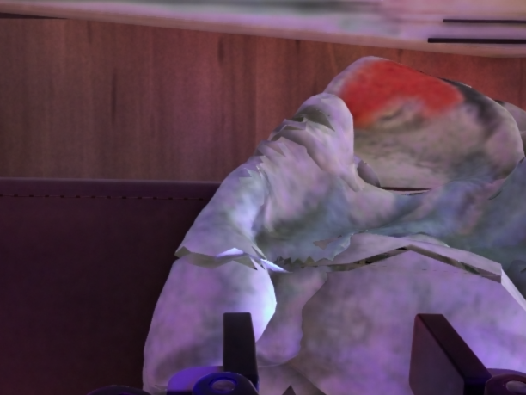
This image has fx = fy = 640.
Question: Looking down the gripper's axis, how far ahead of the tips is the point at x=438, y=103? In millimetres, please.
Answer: 107 mm

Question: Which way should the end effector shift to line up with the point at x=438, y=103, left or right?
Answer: right

